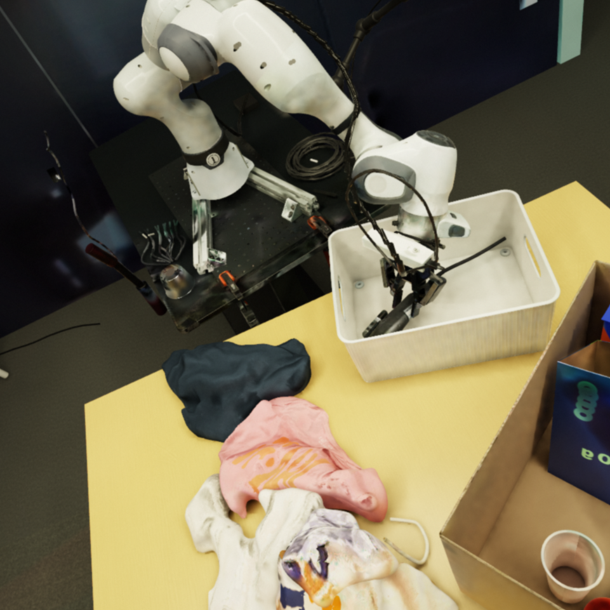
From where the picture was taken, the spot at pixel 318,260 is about 8 ft away.
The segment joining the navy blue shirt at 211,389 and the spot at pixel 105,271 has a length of 6 ft.
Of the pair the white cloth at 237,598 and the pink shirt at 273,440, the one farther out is the pink shirt.
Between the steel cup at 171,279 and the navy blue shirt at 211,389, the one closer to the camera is the navy blue shirt.
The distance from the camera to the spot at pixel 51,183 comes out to 8 ft.
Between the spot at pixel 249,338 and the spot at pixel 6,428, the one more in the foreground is the spot at pixel 249,338.
